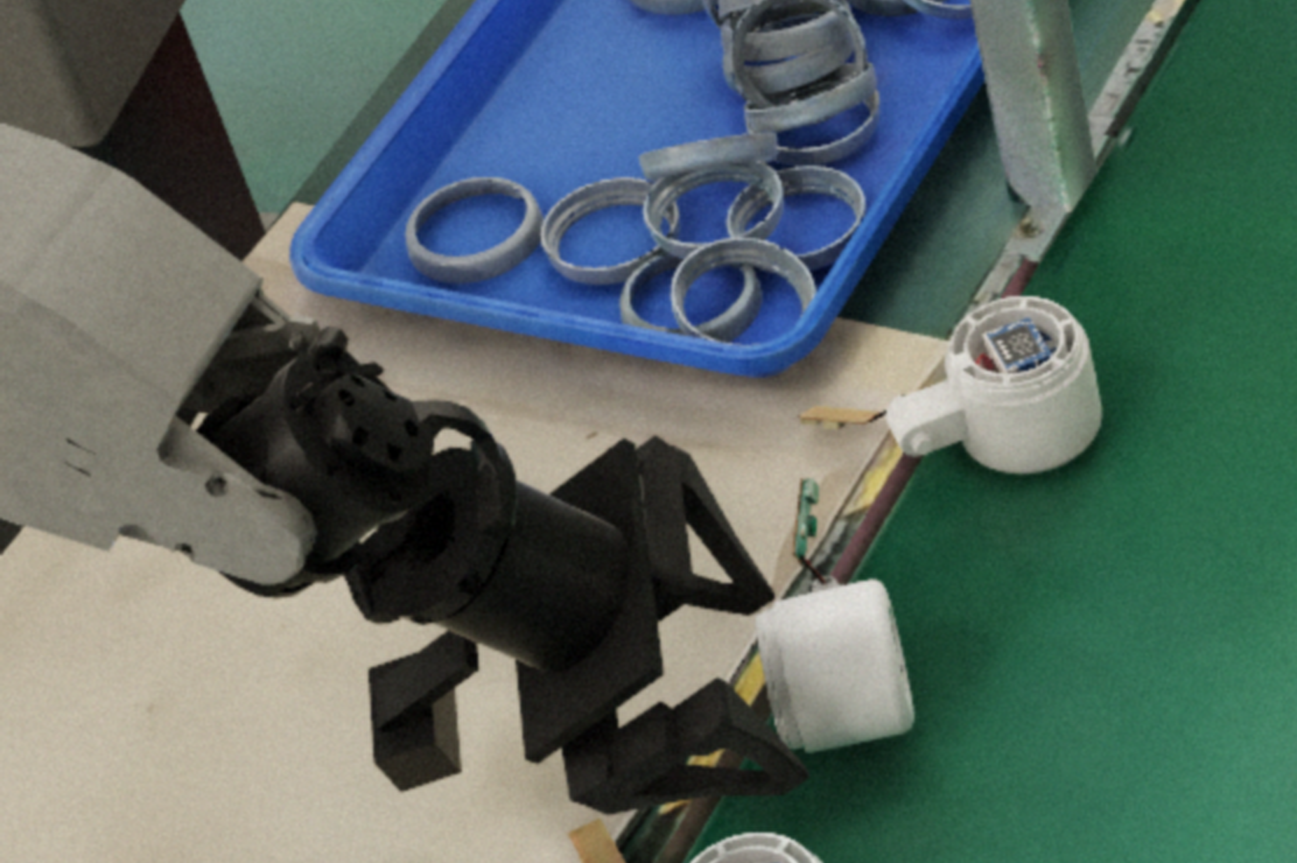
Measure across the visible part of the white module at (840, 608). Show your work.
True size ≈ 5.0 cm
Edge pixels: (755, 625), (888, 599)
Apparent size = √((888 − 755)² + (625 − 599)²) = 136 px
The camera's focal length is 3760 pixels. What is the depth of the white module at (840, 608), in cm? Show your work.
Depth = focal length × true size ÷ apparent size = 3760 × 5.0 ÷ 136 = 138.2 cm
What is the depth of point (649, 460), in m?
1.356
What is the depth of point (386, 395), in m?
1.245
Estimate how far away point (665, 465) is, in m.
1.359
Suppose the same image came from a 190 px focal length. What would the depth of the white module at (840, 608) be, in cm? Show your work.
Depth = focal length × true size ÷ apparent size = 190 × 5.0 ÷ 136 = 7.0 cm
